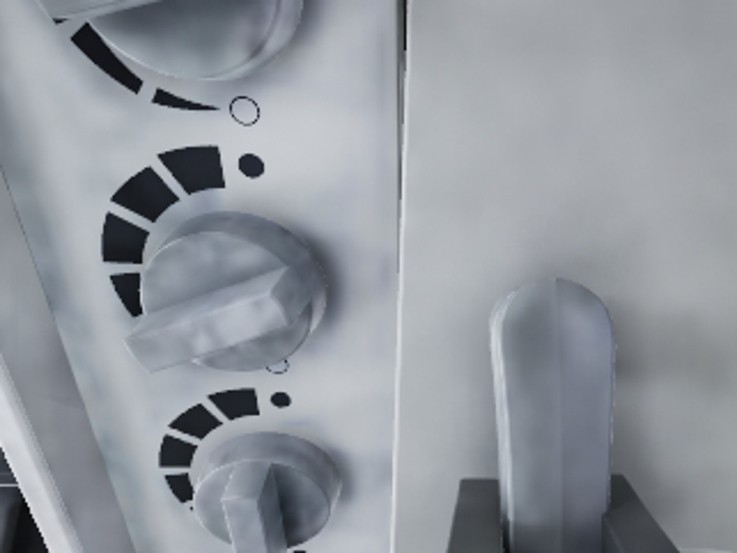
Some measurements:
- camera-to-point at (515, 352) distance: 7 cm
- camera-to-point at (458, 411) distance: 10 cm
- camera-to-point at (506, 308) distance: 8 cm
- camera-to-point at (728, 430) distance: 9 cm
